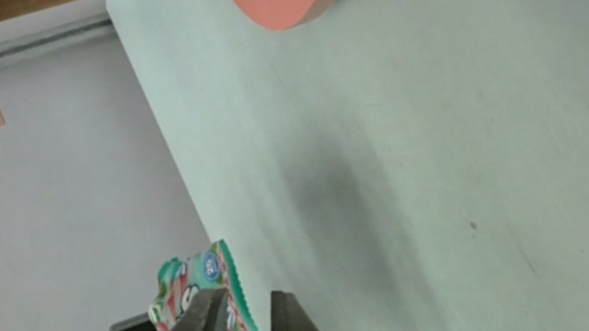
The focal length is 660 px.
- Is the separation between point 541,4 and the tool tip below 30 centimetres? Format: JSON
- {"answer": true}
